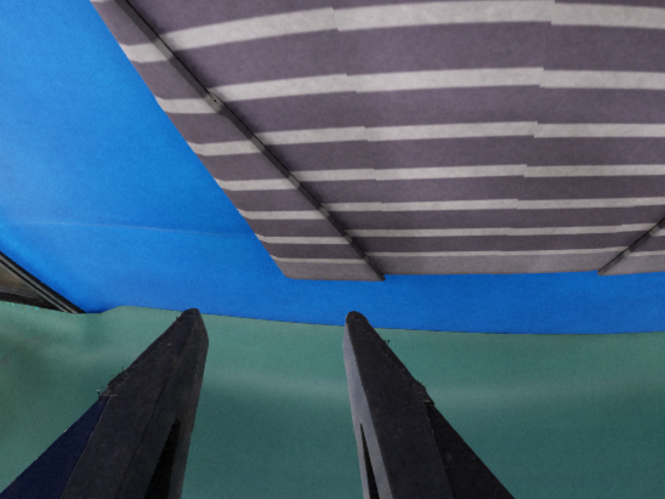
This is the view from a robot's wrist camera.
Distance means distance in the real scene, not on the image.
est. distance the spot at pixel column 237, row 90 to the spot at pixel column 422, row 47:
6.3 cm
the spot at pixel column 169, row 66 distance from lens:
13.9 cm
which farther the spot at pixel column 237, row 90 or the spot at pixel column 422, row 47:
The spot at pixel column 237, row 90
